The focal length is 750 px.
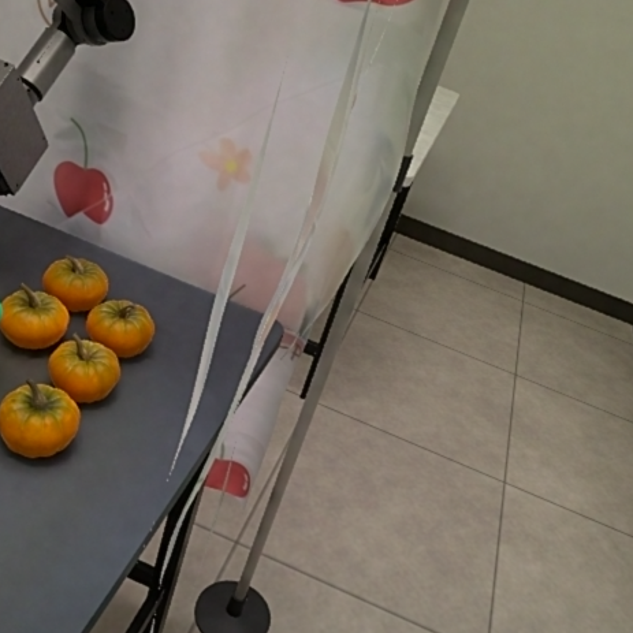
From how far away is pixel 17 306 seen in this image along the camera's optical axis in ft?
2.823

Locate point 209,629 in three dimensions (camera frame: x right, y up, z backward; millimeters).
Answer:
(-212, -624, -1465)

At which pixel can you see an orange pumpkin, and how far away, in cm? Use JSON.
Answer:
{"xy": [32, 420], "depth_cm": 72.2}

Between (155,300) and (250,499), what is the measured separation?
2.909 feet

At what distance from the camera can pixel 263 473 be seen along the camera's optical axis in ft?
6.179

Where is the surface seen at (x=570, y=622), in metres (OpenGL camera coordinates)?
(0.601, -0.726, -1.769)

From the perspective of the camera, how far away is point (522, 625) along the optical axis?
67.73 inches

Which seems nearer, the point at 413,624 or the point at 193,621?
the point at 193,621

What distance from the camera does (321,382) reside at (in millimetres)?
1183

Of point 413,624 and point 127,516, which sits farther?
point 413,624

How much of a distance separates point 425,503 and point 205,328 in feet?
3.747

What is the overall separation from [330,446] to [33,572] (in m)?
1.437

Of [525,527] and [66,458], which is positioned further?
[525,527]

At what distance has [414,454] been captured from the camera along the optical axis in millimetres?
2121

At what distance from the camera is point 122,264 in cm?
110.0

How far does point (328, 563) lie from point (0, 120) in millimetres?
1239

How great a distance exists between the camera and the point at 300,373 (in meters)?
2.283

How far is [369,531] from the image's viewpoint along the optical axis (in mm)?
1826
